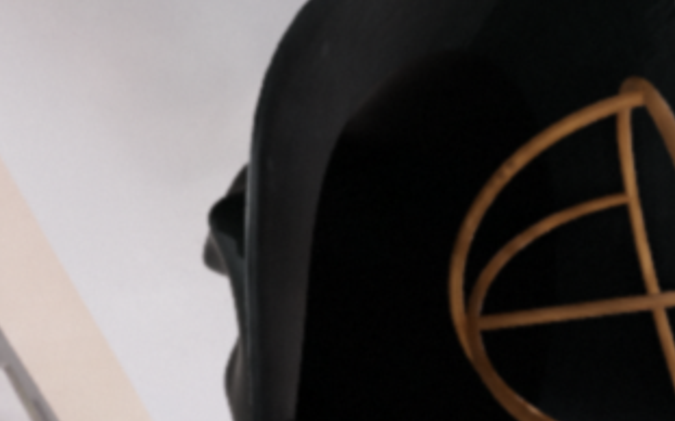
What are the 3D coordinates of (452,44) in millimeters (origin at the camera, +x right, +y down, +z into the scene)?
(40, -58, 217)

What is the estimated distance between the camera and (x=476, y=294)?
27.0 centimetres

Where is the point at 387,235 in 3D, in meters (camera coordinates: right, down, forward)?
(0.028, 0.013, 0.351)

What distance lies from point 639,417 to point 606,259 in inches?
2.97

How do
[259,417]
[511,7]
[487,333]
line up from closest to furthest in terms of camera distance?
1. [259,417]
2. [511,7]
3. [487,333]

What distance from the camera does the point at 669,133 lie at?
0.180 metres

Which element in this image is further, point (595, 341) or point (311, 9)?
point (595, 341)

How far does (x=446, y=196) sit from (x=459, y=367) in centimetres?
8.7

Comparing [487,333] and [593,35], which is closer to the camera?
[593,35]

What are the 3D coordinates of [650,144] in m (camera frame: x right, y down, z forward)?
(0.147, -0.031, 0.293)

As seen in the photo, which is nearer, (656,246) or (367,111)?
(367,111)

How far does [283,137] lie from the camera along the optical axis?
0.115 metres

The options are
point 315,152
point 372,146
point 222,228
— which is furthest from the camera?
point 372,146

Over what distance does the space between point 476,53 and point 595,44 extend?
0.064 metres

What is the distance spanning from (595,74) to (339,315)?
17.0 cm

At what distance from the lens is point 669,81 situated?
0.278m

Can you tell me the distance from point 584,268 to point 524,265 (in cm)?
3.0

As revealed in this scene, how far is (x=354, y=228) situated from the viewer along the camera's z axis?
345mm

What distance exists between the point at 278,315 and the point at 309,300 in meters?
0.215

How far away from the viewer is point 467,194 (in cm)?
33.3

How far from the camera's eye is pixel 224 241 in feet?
0.635

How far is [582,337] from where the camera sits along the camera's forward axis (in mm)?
324

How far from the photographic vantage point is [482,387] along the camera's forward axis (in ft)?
1.054
